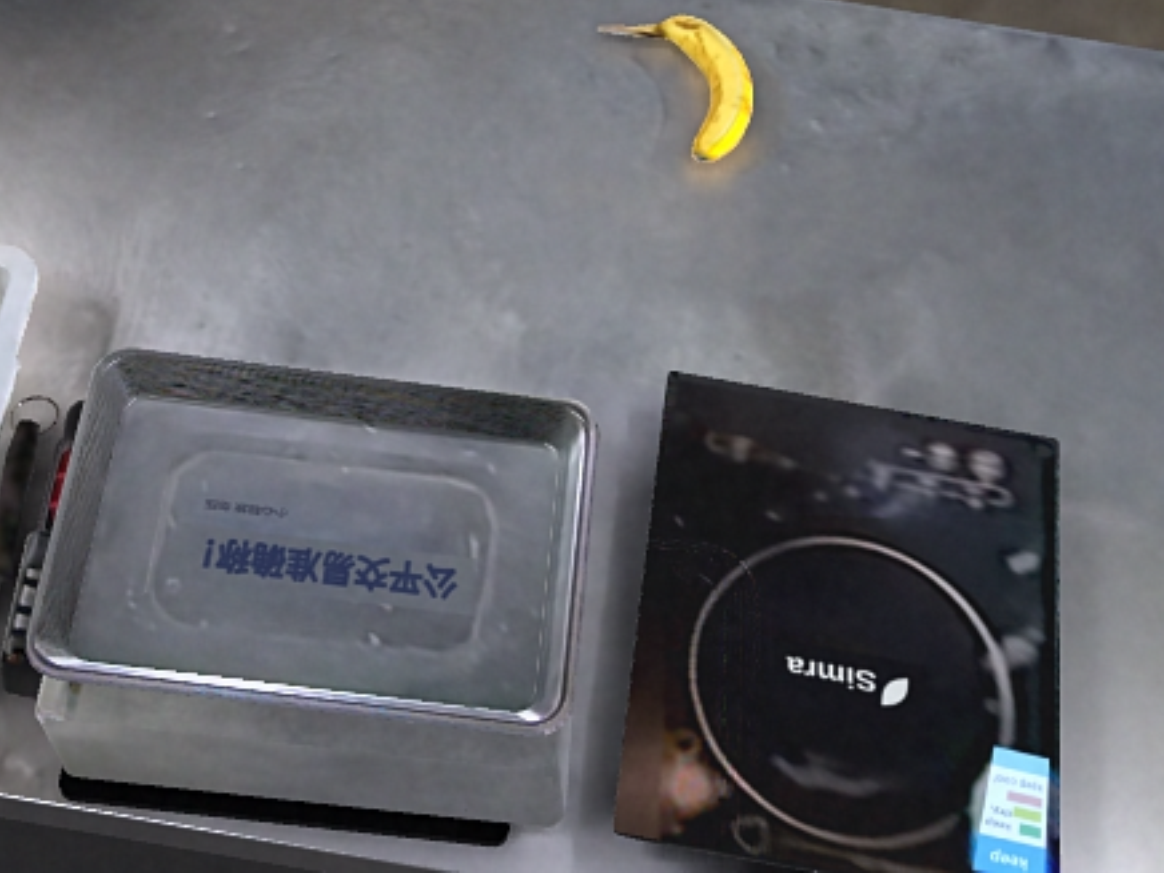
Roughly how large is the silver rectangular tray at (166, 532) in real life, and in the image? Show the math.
Physical span ≈ 33.8 cm
Edge pixels: (59, 509), (586, 573)
Span in the image = √((586 - 59)² + (573 - 509)²) = 531 px
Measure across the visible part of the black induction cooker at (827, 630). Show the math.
Physical span ≈ 28.7 cm
Edge pixels: (638, 608), (1059, 659)
Span in the image = √((1059 - 638)² + (659 - 608)²) = 424 px
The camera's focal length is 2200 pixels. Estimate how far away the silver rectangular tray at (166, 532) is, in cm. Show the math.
Distance = focal length · physical span / span in the image = 2200 · 33.8 / 531 = 140.0 cm
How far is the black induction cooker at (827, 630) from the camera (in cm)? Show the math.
Distance = focal length · physical span / span in the image = 2200 · 28.7 / 424 = 148.9 cm
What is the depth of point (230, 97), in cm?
178.1
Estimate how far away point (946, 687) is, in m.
1.468
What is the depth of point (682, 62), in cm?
184.1
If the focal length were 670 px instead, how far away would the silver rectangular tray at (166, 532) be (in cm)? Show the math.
Distance = focal length · physical span / span in the image = 670 · 33.8 / 531 = 42.6 cm
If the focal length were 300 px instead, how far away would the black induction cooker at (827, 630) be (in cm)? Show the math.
Distance = focal length · physical span / span in the image = 300 · 28.7 / 424 = 20.3 cm
